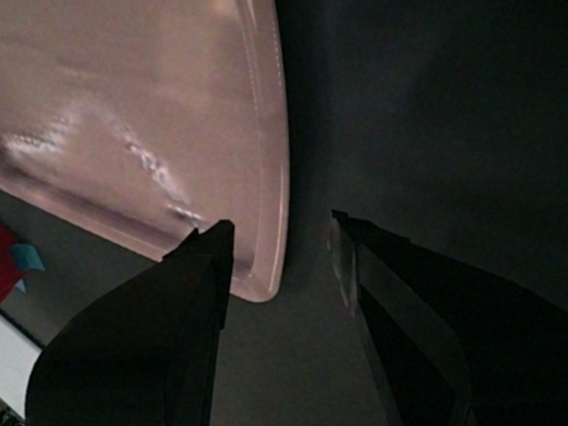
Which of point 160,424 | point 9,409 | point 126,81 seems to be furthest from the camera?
point 9,409

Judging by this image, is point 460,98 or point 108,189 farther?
point 108,189

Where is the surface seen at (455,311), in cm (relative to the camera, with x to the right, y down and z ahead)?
(2.7, 1.6, 7.8)

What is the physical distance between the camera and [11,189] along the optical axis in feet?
0.934

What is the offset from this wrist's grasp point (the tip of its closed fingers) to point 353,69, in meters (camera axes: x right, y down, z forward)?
(0.023, -0.048, 0.006)

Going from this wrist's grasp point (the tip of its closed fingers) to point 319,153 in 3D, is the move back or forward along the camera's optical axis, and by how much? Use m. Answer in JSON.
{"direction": "forward", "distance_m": 0.029}

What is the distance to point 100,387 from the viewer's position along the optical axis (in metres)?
0.067

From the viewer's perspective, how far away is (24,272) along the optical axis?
0.366 metres

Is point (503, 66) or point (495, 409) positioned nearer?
point (495, 409)

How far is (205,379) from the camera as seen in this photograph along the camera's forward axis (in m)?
0.108

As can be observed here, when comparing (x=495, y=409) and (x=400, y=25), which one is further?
(x=400, y=25)

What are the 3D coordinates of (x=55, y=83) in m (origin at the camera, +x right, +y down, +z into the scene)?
(-0.109, -0.061, 0.226)

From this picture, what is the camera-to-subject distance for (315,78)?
0.158 meters

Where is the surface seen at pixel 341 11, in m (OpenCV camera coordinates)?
(0.017, -0.059, 0.142)

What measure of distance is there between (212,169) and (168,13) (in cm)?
6.2

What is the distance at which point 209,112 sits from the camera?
185 mm

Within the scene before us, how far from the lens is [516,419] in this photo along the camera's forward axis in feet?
0.223

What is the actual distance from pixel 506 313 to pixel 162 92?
0.156 m

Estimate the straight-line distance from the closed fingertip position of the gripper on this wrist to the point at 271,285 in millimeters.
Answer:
65

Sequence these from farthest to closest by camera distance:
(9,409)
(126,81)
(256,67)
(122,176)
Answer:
(9,409)
(122,176)
(126,81)
(256,67)

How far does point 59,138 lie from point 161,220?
7.1 cm

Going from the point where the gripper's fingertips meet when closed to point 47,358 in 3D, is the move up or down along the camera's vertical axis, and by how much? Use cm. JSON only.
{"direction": "down", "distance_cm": 1.7}

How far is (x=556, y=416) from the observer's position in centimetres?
6.8

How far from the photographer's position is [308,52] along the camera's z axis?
0.154m

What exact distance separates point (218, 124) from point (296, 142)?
0.033m

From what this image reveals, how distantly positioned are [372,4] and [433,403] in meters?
0.104

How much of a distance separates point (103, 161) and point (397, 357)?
7.17 inches
